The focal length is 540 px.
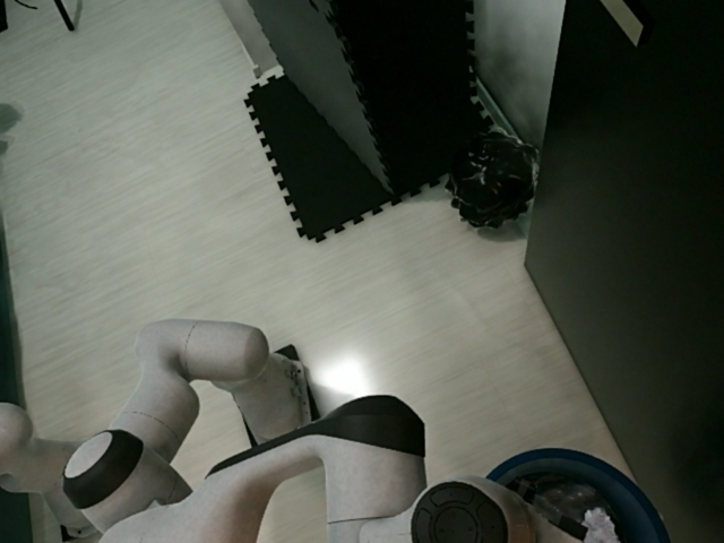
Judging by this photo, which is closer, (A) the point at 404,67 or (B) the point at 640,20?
(B) the point at 640,20

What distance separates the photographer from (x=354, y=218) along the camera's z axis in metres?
1.437

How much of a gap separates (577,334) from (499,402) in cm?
23.7

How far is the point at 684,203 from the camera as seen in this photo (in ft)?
1.740

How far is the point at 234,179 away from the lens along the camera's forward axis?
158.5 centimetres

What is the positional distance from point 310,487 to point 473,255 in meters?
0.664

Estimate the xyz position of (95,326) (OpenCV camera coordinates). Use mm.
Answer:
(-737, 152, 1505)

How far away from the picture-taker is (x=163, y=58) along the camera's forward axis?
1.837 meters

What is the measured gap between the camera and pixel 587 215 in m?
0.786

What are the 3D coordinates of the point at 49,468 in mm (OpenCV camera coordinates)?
(-662, 418, 1151)

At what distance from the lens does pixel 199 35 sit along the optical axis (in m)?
1.839

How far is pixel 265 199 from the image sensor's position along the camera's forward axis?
1535 mm

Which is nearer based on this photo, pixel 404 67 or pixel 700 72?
pixel 700 72

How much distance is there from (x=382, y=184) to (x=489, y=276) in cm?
37.2

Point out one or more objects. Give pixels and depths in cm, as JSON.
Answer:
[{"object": "black bag", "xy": [490, 167], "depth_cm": 117.0}]

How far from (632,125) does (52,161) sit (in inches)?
70.09

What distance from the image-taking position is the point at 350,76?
1.018m
